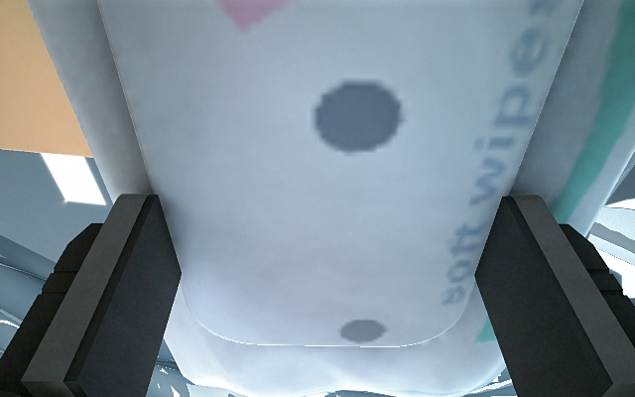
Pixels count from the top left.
pixel x=252, y=287 depth (from camera) - 0.095 meters
pixel x=293, y=141 depth (from camera) - 0.071 meters
pixel x=477, y=163 observed depth - 0.073 meters
viewer distance to pixel x=468, y=91 - 0.065 meters
range to pixel x=171, y=141 - 0.071 meters
distance camera to pixel x=529, y=142 - 0.074 meters
pixel x=625, y=70 depth - 0.067 meters
